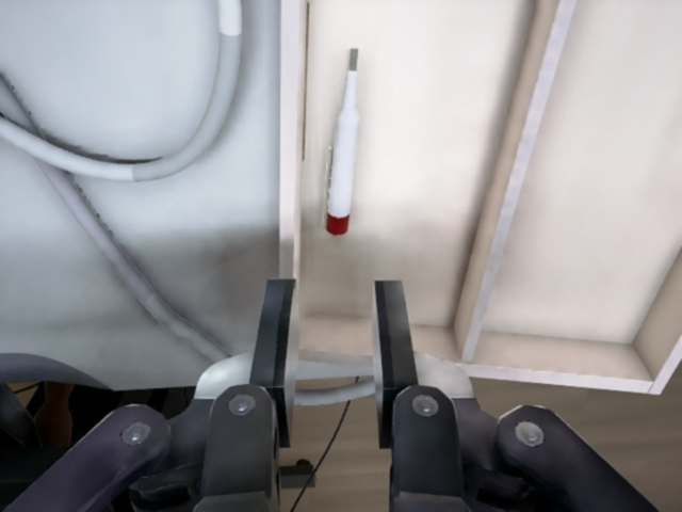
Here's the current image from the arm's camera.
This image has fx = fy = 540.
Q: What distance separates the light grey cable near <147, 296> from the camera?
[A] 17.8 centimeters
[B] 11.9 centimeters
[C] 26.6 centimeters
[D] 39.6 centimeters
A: C
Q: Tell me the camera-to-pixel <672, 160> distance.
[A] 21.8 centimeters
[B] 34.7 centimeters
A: A
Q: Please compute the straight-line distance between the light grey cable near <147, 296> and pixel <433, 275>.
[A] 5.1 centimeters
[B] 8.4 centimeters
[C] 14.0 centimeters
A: C
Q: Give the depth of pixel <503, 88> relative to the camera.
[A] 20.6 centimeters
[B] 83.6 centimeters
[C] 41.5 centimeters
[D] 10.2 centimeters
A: A
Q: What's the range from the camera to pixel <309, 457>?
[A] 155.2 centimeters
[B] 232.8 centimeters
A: A
